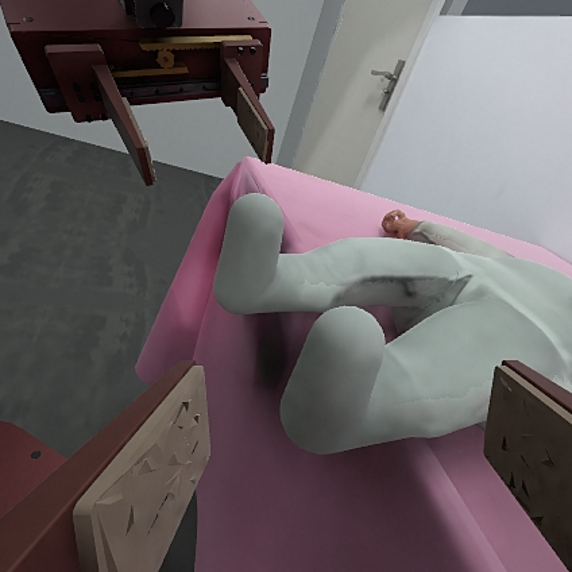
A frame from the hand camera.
The depth of the spot at 14,483 is 20in.
The camera's distance to the spot at 37,62 comes out to 8in.
Straight-line distance, the cream door seen at 350,136 to the spot at 37,62: 71in.
The distance between the lens and the spot at 537,321 is 7in.
The distance from the spot at 247,128 to the spot at 82,66 is 3in.
The estimated distance from the spot at 537,321 to the spot at 14,483 is 27in.
Measured from the camera, the cream door seen at 350,136 is 72in away.
